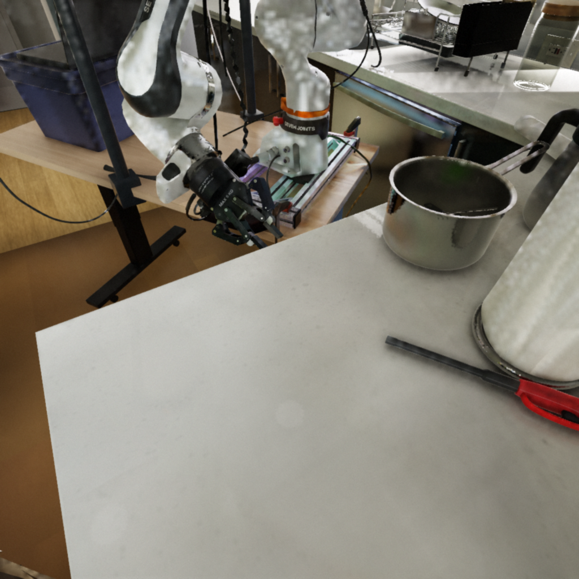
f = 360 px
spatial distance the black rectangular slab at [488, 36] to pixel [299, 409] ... 1364 mm
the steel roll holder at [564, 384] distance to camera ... 391 mm
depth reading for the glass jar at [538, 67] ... 1073 mm
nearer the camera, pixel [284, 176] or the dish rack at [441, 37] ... pixel [284, 176]
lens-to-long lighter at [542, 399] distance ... 371 mm
